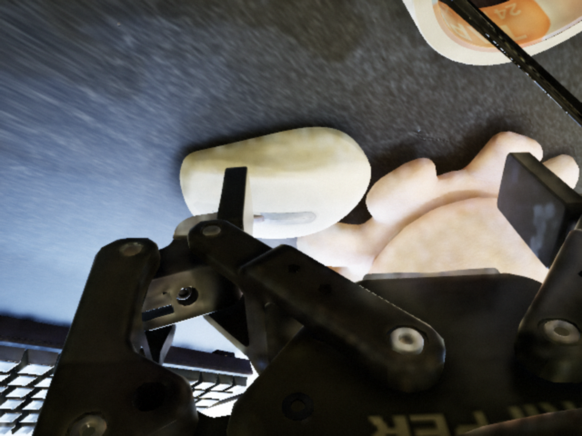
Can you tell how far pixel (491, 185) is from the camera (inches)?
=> roughly 10.5 in
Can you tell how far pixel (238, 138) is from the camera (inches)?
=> roughly 8.7 in
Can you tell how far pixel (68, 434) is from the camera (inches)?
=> roughly 2.7 in
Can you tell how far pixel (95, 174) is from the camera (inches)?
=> roughly 8.7 in
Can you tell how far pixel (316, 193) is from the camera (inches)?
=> roughly 8.5 in
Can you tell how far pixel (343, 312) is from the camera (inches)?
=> roughly 3.2 in
